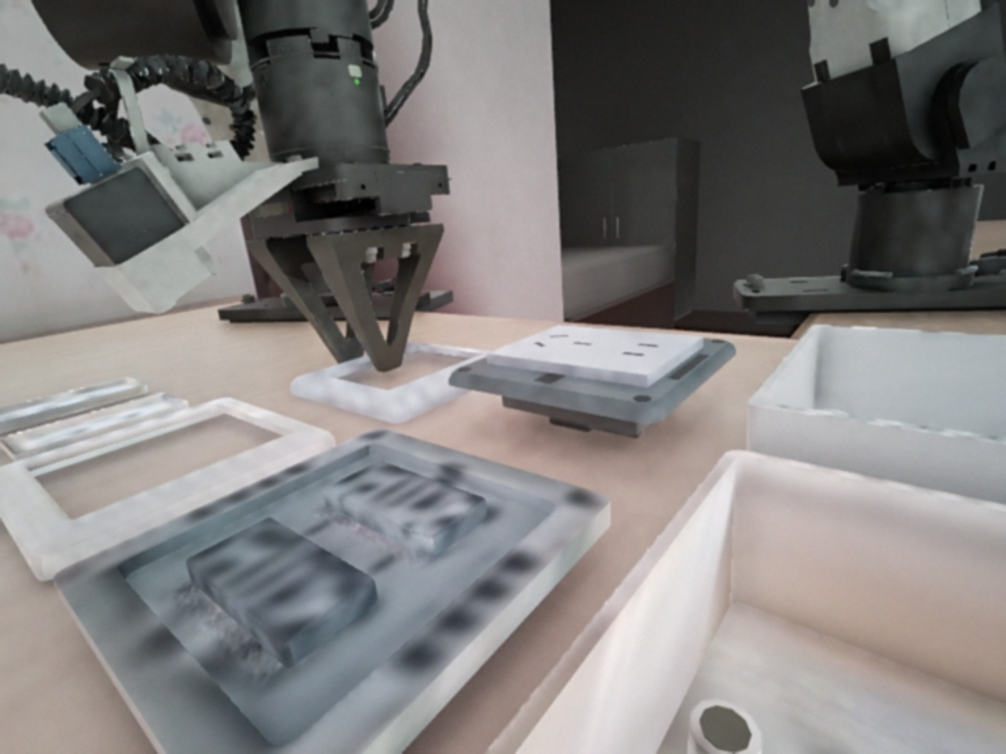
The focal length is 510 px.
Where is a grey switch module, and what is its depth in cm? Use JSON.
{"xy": [335, 613], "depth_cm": 8.4}
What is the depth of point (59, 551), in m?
0.127
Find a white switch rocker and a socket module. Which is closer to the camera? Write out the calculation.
White switch rocker: at (24, 418), depth ≈ 23.9 cm
Socket module: at (604, 368), depth ≈ 16.1 cm
Comparison: 16.1 < 23.9
Closer to the camera: socket module
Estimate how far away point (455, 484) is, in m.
0.129
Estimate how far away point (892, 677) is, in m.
0.081
